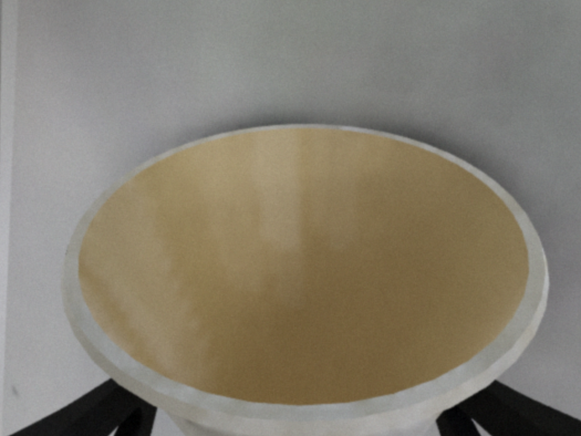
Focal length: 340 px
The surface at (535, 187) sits 0.10 m from the camera.
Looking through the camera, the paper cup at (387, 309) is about 0.11 m away.
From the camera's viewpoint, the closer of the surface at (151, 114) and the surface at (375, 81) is the surface at (375, 81).
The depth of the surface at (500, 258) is 0.07 m.
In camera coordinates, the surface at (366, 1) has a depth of 0.09 m.
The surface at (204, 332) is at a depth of 0.11 m.
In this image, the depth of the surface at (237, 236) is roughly 0.11 m.
